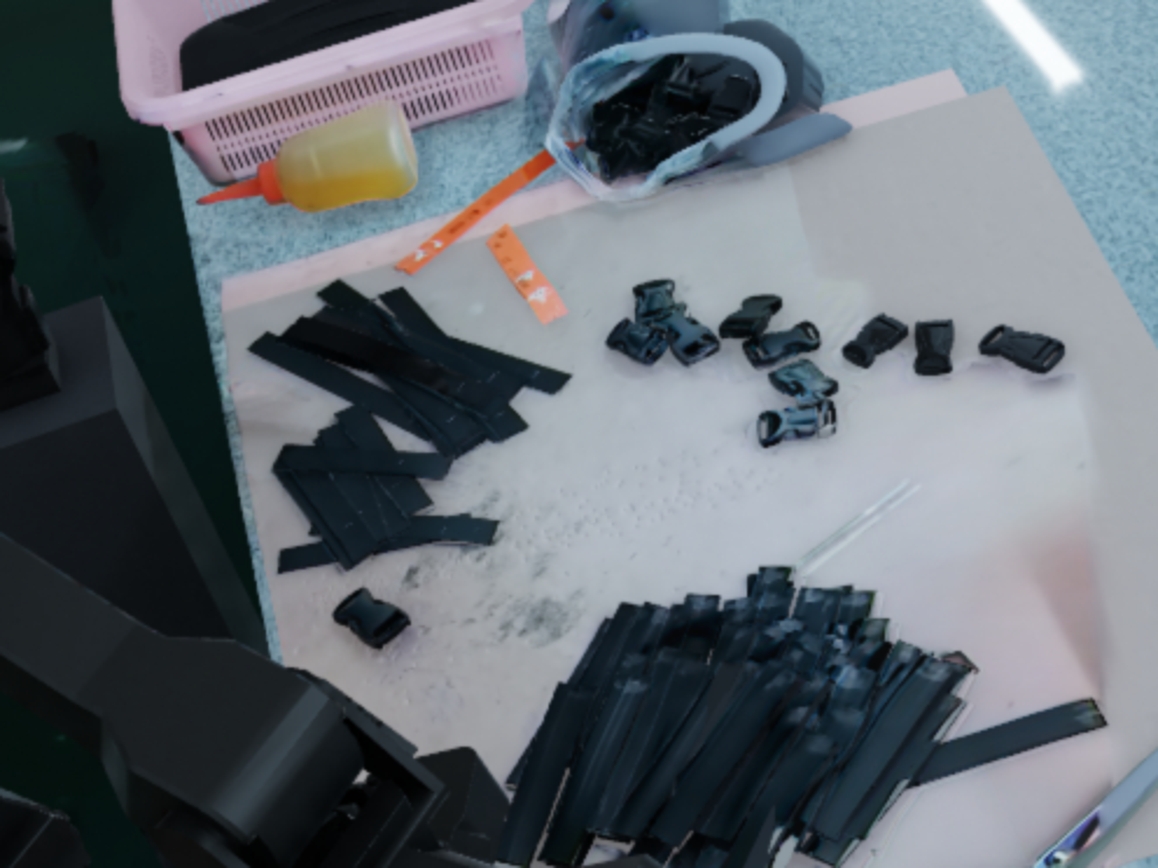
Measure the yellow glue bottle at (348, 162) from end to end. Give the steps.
Real size ≈ 10.4 cm
Opposite edges: (277, 186), (412, 141)
Size in pixels = √((412 - 277)² + (186 - 141)²) = 142 px
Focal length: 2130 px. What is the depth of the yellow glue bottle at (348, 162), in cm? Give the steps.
Depth = focal length × real size / size in pixels = 2130 × 10.4 / 142 = 156.0 cm
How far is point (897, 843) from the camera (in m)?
1.06
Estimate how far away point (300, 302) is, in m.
1.51
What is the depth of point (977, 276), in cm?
135.3
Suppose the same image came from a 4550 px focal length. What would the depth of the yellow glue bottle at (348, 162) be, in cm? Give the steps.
Depth = focal length × real size / size in pixels = 4550 × 10.4 / 142 = 333.2 cm
